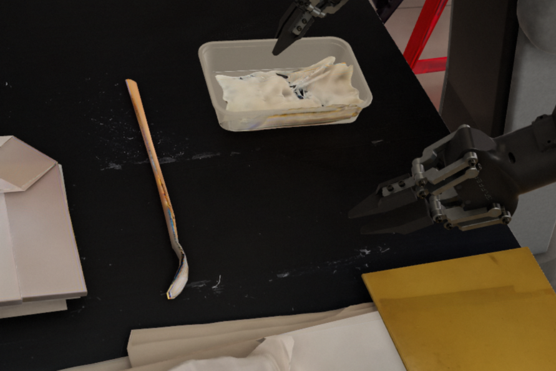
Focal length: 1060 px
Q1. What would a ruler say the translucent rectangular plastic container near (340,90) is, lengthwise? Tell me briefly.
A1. I'd put the translucent rectangular plastic container near (340,90) at 175 millimeters.

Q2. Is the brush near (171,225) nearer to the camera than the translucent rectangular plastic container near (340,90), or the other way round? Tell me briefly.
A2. Should be the brush.

